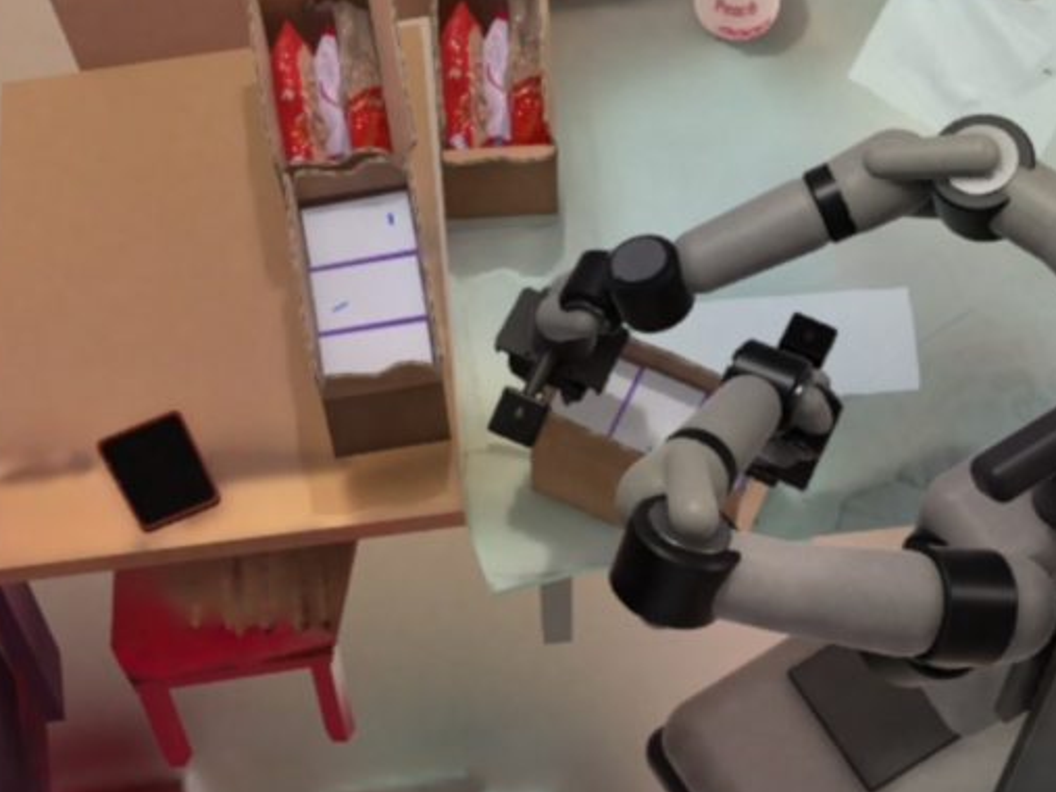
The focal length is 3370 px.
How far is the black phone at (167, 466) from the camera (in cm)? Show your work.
True span ≈ 8.1 cm
Edge pixels: (118, 491), (199, 452)
Span in pixels = sqrt((199 - 118)^2 + (491 - 452)^2) = 90 px
Depth = focal length * true span / span in pixels = 3370 * 8.1 / 90 = 303.3 cm
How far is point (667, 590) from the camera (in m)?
2.434
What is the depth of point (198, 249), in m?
3.149
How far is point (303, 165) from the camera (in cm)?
297.2
